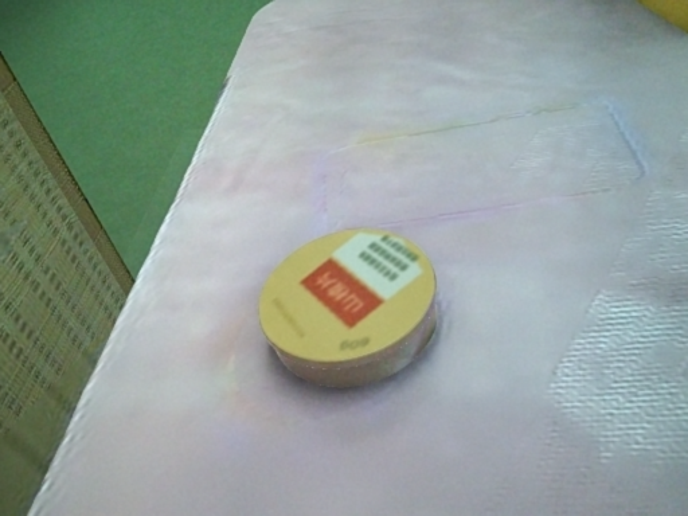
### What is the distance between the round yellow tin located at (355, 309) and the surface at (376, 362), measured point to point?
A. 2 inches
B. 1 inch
B

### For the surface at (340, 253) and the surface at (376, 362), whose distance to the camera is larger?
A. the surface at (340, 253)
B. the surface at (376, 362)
A

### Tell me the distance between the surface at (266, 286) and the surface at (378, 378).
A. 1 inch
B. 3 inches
B

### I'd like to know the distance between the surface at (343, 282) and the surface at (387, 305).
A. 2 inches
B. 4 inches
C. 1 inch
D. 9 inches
C

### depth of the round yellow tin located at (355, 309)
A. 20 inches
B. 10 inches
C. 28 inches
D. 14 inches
B

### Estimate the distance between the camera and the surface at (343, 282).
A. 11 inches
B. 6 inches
A

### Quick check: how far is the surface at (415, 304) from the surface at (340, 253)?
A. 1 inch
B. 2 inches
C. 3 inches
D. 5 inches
B

